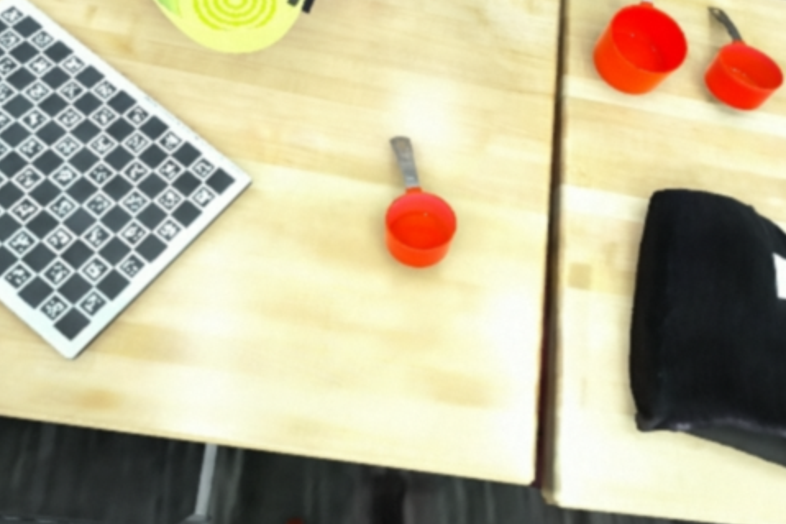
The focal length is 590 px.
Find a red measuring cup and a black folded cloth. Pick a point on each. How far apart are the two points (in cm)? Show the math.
Red measuring cup: pixel (755, 73), depth ≈ 67.9 cm
Black folded cloth: pixel (757, 304), depth ≈ 52.7 cm
Gap across the image ≈ 24.6 cm
Depth gap = 67.9 - 52.7 = 15.2 cm
Distance = √(gap across the image² + depth gap²) = √(24.6² + 15.2²) = 28.9 cm
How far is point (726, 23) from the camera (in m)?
0.693
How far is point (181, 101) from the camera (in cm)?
56.2
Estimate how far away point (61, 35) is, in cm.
55.9
